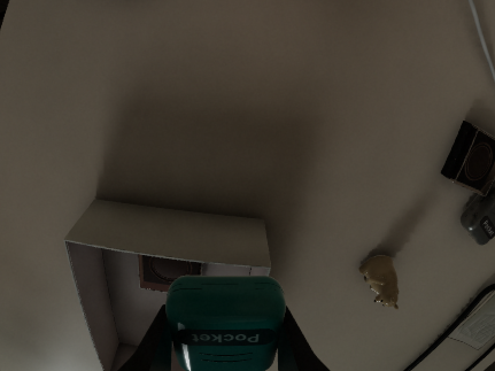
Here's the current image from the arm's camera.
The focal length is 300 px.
Query: In gripper terms, how much left/right and up/down until the tool tip points at the grey case at pixel (478, 224)?
Result: 19.1 centimetres to the right, then 0.1 centimetres up
Query: What's the offset between my fingertips and the white cable at pixel (470, 0), per axis of my own frame?
Result: 13.6 centimetres to the right, then 14.7 centimetres up, then 3.9 centimetres forward
Query: What lateral offset separates the beige bear figurine at pixel (376, 270) from the gripper's fingertips?
Result: 10.8 centimetres to the right
Query: what correction lines the end effector up with the black case at pixel (480, 167)? horizontal and vertical
Result: 17.4 centimetres to the right, then 4.7 centimetres up
Query: Robot self-check: advance 20 centimetres in gripper direction; still short of the grey case at pixel (478, 224)? Return a boolean.
Result: false
Query: Along the gripper's forward direction, how far do the fingertips have left to the beige bear figurine at pixel (376, 270)?
Result: about 7.9 centimetres
